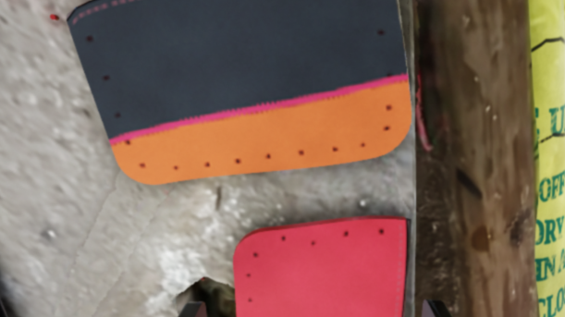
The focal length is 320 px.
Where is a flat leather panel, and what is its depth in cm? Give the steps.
Location: (226, 39)
Edge pixels: (91, 92), (405, 52)
Size in the image = √((405 − 91)² + (92 − 52)²) = 317 px
Physical size ≈ 11.1 cm
Distance = focal length × physical size ÷ size in the image = 320 × 11.1 ÷ 317 = 11.2 cm
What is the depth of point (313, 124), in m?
0.118
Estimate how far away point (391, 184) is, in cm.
12.9
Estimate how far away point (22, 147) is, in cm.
12.3
